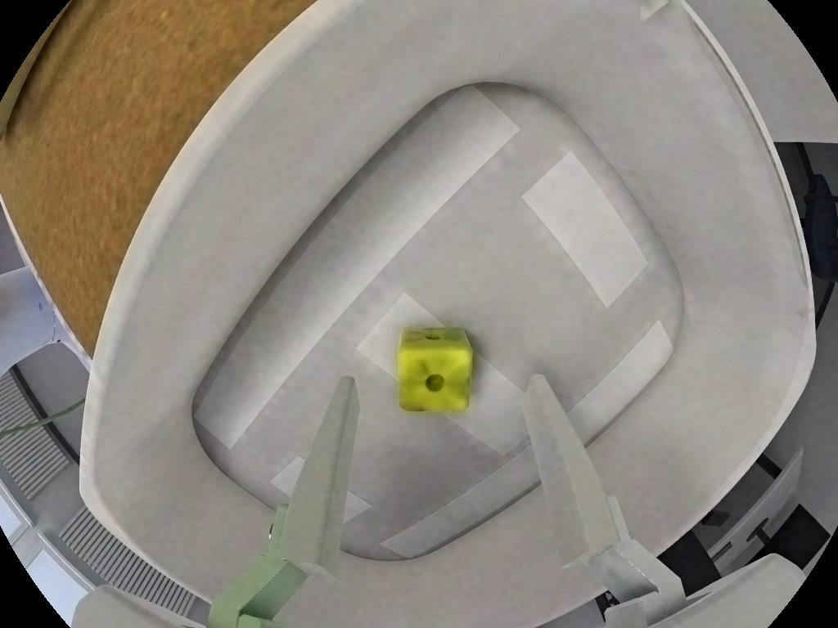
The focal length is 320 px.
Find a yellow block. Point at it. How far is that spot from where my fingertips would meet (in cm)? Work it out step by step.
Where the fingertips would meet: pixel (443, 392), depth ≈ 11.9 cm
Yellow block: pixel (430, 372), depth ≈ 14.8 cm
Ahead = object depth - fingertip depth = 14.8 - 11.9 = 2.9 cm
Right of the fingertips ≈ -0.4 cm
Down from the fingertips ≈ -0.2 cm
Total distance = sqrt(ahead^2 + right^2 + down^2) = sqrt(2.9^2 + (-0.4)^2 + (-0.2)^2) = 2.9 cm
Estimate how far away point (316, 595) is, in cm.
18.3
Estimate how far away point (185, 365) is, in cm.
14.4
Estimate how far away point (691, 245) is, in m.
0.143
